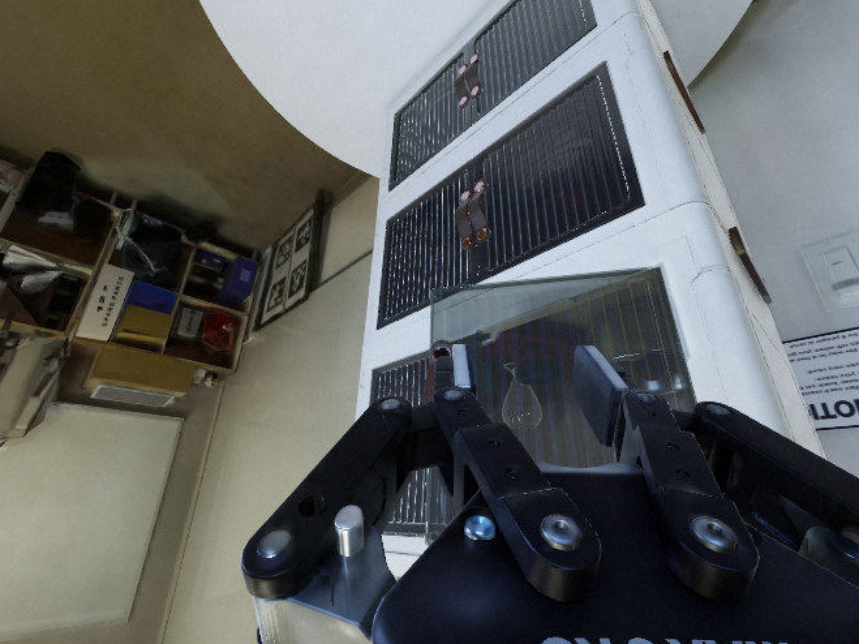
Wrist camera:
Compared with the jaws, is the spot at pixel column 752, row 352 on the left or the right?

Right

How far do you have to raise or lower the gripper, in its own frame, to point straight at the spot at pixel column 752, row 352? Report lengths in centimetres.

Down by 4 cm

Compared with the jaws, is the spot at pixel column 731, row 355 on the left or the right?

Right

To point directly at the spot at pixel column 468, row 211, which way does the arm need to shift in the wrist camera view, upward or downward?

Up

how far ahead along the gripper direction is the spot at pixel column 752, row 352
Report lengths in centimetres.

9 cm

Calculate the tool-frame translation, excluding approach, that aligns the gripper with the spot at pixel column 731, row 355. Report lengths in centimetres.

Right by 16 cm, down by 4 cm

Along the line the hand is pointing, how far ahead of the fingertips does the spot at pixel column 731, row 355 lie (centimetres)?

9 cm

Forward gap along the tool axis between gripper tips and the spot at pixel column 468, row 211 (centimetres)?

37 cm

